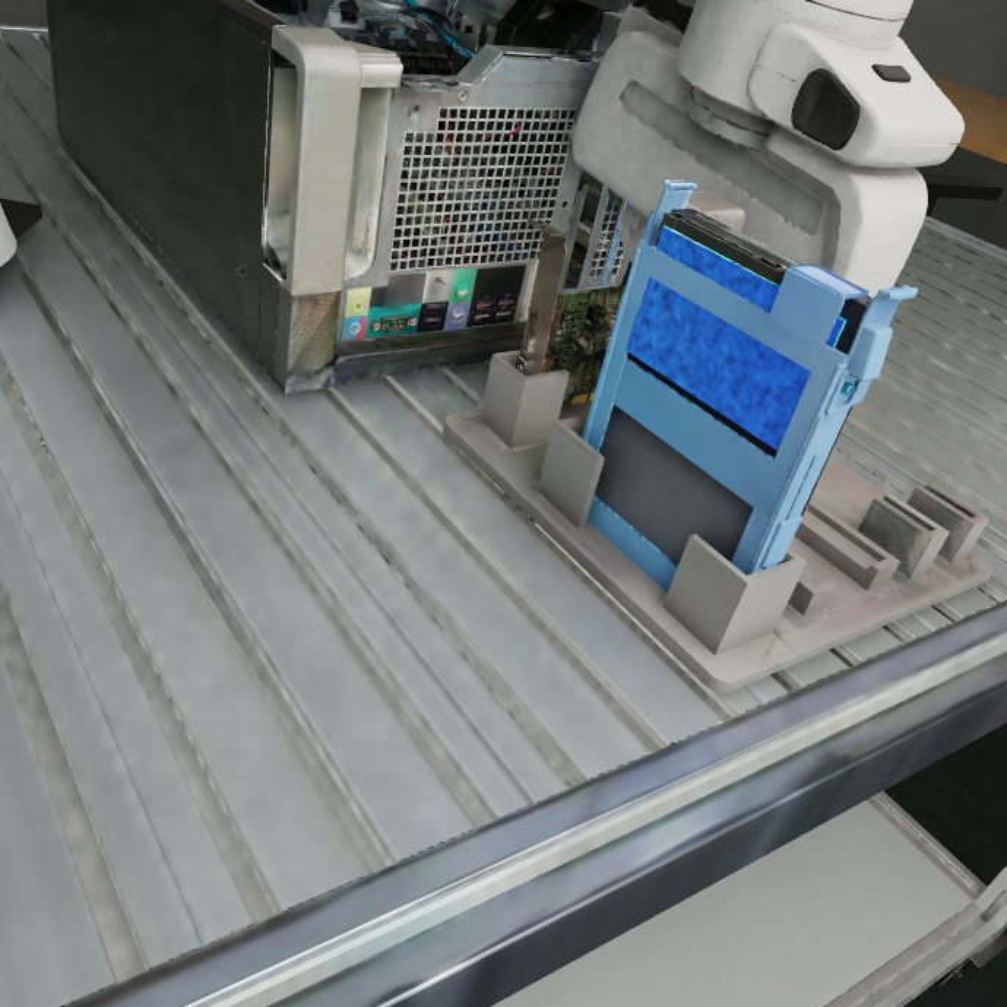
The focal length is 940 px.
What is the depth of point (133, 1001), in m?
0.255
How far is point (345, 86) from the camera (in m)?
0.435
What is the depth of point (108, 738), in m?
0.323
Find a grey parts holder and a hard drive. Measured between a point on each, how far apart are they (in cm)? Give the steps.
Grey parts holder: pixel (727, 636), depth ≈ 39.2 cm
Hard drive: pixel (724, 411), depth ≈ 37.5 cm
Gap in the image plane ≈ 9.1 cm
Depth gap = 39.2 - 37.5 = 1.7 cm
Straight-line distance = √(gap in the image plane² + depth gap²) = √(9.1² + 1.7²) = 9.3 cm
